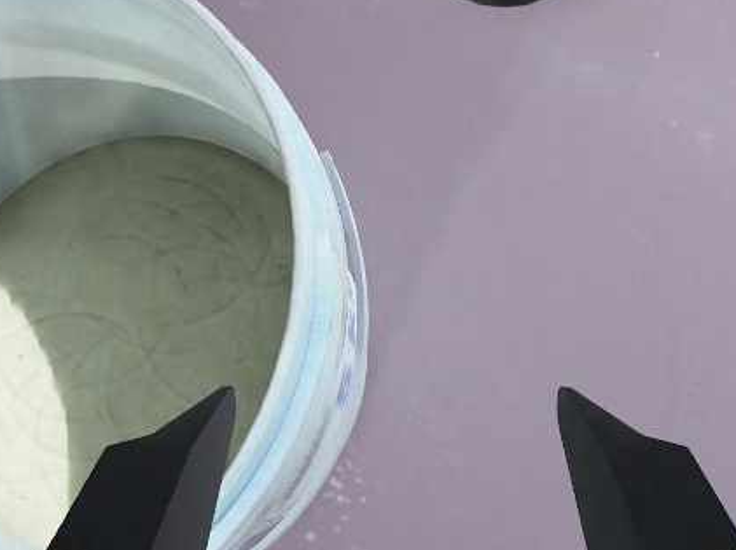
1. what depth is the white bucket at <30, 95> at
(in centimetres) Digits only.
33.5
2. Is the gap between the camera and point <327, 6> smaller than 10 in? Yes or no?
no
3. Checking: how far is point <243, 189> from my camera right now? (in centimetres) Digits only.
37.0
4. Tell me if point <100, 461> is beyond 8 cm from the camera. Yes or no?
yes
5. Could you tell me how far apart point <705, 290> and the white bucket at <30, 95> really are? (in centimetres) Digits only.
28.3
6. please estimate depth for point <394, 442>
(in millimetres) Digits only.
381
